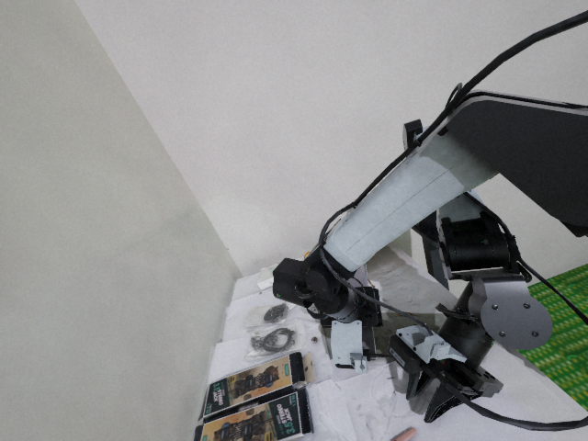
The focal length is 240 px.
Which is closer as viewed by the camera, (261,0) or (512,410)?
(512,410)

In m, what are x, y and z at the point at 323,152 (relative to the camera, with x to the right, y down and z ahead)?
(0.110, -0.248, 0.898)

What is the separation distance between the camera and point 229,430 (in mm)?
421

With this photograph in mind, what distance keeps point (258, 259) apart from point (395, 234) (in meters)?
0.825

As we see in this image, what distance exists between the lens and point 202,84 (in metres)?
0.796

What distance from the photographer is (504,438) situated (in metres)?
0.315

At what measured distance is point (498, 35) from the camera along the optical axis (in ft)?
2.659

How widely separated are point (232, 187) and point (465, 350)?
0.806 m

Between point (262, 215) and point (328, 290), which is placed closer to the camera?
point (328, 290)

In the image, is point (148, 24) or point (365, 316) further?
point (148, 24)

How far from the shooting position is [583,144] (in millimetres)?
143

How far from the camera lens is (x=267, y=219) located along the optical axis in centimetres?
96.8

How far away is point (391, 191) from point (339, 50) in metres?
0.765

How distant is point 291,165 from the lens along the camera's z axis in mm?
905

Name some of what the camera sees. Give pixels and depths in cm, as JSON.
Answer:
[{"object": "bag", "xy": [294, 333], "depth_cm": 58.1}, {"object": "earphone box", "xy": [220, 403], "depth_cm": 47.2}]

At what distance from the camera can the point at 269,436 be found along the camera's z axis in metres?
0.392

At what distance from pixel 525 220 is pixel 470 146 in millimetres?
1246

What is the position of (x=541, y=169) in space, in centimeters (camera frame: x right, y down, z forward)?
(16.0, -3.3, 15.8)
